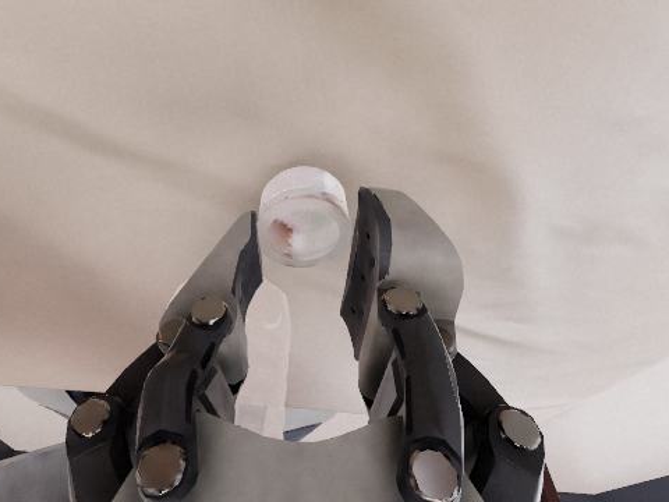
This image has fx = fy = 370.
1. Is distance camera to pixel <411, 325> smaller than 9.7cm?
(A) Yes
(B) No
A
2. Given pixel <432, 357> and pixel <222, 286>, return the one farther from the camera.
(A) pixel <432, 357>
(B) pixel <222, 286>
B
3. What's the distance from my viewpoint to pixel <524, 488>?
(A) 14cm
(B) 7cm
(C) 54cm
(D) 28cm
B
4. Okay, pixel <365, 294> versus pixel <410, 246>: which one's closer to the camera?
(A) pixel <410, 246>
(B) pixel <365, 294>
A
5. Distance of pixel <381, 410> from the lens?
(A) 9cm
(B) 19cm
A
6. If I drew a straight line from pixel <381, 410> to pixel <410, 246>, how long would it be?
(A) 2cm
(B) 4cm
B
